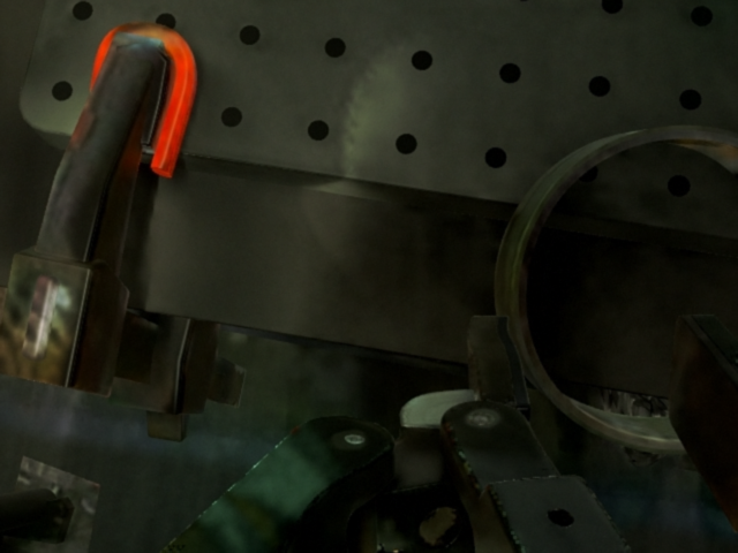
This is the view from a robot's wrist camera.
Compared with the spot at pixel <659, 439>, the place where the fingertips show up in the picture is higher.
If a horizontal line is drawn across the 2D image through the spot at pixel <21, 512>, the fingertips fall above it.
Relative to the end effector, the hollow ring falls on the right.
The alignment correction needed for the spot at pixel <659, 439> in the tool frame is 3.2 cm to the right and 4.6 cm down.
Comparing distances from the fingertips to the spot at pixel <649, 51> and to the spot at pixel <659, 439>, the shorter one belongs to the spot at pixel <659, 439>.
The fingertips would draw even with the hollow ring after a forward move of 5.1 cm.
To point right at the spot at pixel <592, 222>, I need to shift 1.8 cm to the right and 0.1 cm up.
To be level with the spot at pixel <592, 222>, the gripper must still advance 8.8 cm.
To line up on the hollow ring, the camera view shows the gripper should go down.
